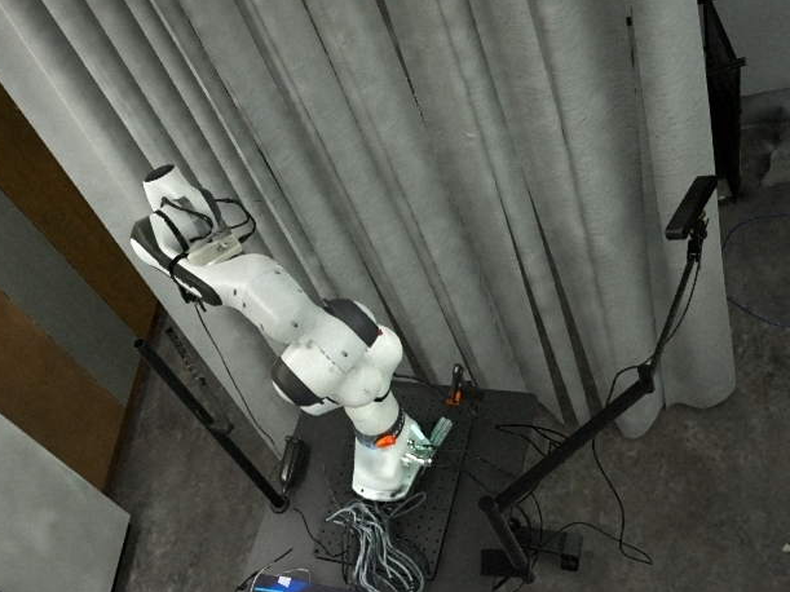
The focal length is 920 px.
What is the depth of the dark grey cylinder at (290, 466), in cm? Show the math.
True size ≈ 13.8 cm
Edge pixels: (286, 492), (295, 438)
Size in pixels = sqrt((295 - 286)^2 + (492 - 438)^2) = 55 px
Depth = focal length * true size / size in pixels = 920 * 13.8 / 55 = 230.8 cm
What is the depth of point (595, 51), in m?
1.857
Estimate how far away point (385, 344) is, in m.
1.923
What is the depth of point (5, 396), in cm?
300.8
